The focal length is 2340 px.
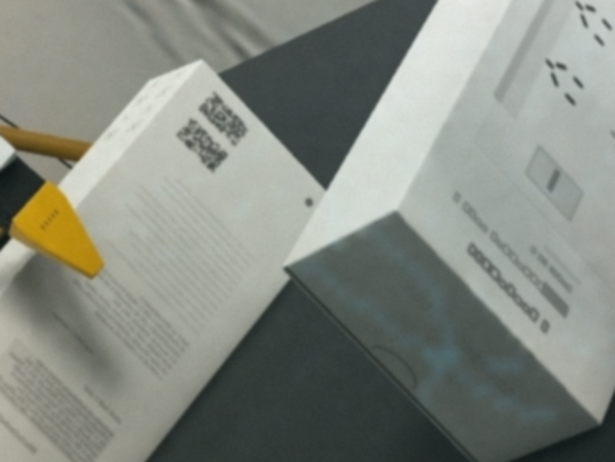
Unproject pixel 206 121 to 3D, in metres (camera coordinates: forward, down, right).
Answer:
(1.191, -0.056, -0.051)

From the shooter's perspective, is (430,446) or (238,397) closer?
(430,446)

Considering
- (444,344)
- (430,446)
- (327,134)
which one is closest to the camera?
(444,344)

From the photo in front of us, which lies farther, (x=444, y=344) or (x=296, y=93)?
(x=296, y=93)

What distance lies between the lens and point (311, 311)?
1147 millimetres

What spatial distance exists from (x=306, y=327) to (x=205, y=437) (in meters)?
0.072

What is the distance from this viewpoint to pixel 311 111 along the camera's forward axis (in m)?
1.421

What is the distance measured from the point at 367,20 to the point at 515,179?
64.7cm

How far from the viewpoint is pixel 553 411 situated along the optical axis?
837mm

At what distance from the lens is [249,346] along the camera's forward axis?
117.4 centimetres

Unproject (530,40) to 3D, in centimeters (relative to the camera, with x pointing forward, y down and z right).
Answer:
(89.2, -7.3, 8.5)

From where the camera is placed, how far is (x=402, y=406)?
0.977m

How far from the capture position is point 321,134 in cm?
136.7

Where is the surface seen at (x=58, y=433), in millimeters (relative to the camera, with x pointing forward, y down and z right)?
(1128, 98, -120)

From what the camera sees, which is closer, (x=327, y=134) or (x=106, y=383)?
(x=106, y=383)

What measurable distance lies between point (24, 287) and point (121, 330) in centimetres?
5.5

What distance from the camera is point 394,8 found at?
1464 millimetres

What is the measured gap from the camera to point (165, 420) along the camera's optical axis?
115.8 cm

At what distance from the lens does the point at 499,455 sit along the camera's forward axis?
0.863 m

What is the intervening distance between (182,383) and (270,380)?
68mm

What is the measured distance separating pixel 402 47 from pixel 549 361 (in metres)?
0.579

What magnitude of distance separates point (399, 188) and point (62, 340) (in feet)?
1.180

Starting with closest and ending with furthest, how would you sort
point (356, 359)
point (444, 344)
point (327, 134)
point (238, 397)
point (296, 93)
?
point (444, 344), point (356, 359), point (238, 397), point (327, 134), point (296, 93)
